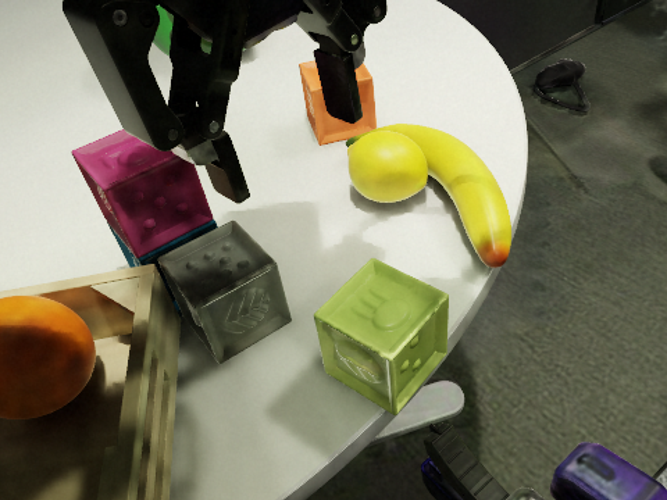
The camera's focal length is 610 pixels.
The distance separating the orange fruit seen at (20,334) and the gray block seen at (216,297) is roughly 10.0 centimetres.
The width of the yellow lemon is 6.0 centimetres.
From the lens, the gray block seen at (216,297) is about 34.9 centimetres away.
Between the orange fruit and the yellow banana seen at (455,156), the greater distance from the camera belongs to the yellow banana.
